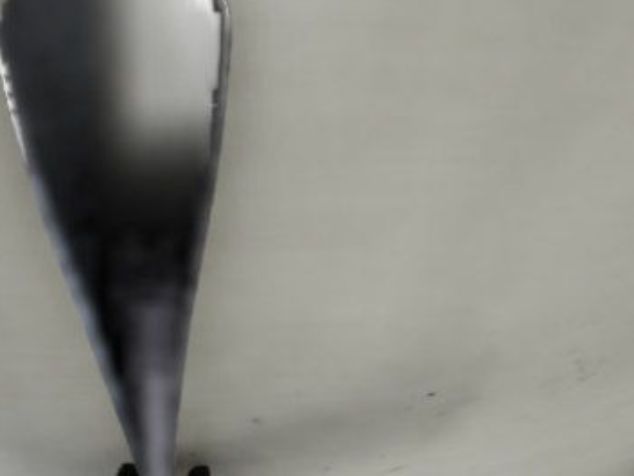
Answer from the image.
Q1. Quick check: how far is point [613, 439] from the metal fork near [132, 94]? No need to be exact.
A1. 23 cm

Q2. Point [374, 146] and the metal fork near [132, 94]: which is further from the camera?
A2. point [374, 146]

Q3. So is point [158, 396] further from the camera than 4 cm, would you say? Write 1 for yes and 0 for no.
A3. 1

